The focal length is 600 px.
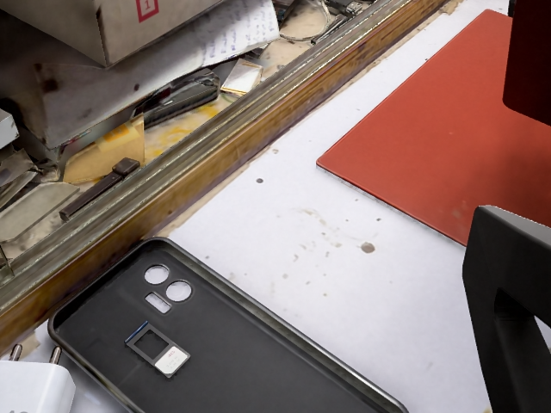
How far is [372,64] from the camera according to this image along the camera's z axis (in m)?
0.48

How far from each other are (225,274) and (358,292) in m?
0.07

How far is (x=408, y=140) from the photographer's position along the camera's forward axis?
415 mm

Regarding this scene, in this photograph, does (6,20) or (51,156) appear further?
(6,20)

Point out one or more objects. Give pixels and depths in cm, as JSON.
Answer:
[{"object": "dark brown bar", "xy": [89, 196], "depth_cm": 33.8}, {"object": "sim tray", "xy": [177, 354], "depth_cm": 29.7}, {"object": "black phone case", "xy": [228, 369], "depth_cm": 29.5}, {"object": "grey plate", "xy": [46, 201], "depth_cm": 34.0}, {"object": "tan flat sheet", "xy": [127, 140], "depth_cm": 37.0}]

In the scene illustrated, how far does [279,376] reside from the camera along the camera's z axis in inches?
11.56

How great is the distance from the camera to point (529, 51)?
31.9 centimetres

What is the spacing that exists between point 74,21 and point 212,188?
0.13 m

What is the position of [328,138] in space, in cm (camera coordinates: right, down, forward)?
(3.7, -4.7, 41.8)

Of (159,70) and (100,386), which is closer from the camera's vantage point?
(100,386)

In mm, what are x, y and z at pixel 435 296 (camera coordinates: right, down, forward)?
(88, 50, 331)

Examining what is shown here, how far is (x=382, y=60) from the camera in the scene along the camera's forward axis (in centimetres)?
48.5

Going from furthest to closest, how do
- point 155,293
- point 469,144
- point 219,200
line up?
point 469,144, point 219,200, point 155,293

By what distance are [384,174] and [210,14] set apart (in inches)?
6.37

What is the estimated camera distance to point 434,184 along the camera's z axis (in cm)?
38.7

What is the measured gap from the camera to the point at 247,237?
35.5 centimetres

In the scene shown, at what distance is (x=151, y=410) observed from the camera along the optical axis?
0.918 ft

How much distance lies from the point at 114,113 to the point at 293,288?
148 millimetres
